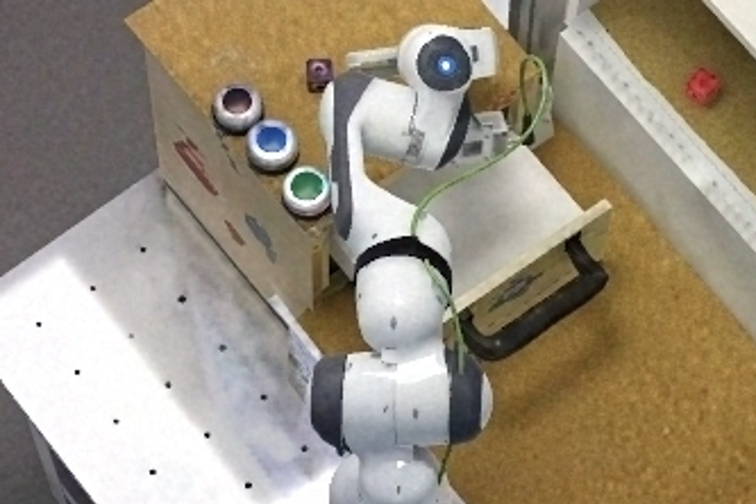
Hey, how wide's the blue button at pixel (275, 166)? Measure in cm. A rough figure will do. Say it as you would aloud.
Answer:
Seven centimetres.
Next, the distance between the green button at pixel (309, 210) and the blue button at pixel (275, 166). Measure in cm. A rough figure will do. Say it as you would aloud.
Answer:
Eight centimetres.
